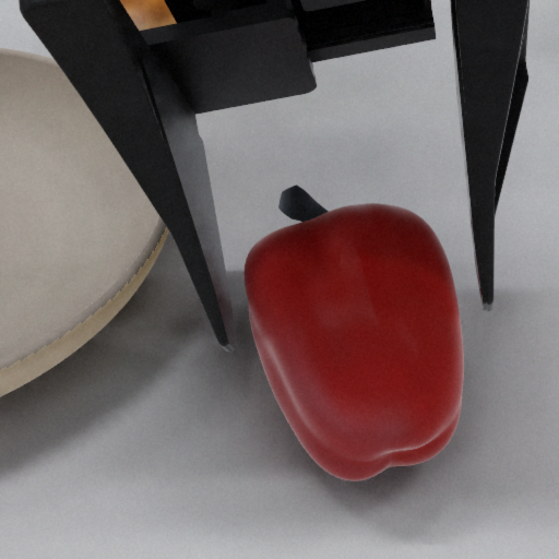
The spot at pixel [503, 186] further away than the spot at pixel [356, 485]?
yes

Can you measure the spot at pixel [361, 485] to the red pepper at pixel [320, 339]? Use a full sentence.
The 3D distance between the spot at pixel [361, 485] and the red pepper at pixel [320, 339] comes to 4.8 centimetres.

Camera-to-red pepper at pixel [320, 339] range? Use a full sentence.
The distance between the lens and the red pepper at pixel [320, 339] is 29.8 centimetres.

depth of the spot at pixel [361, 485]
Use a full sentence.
The depth of the spot at pixel [361, 485] is 31.8 centimetres.

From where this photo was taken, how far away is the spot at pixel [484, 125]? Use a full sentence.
Seen from the camera, the spot at pixel [484, 125] lies at a depth of 29.9 centimetres.

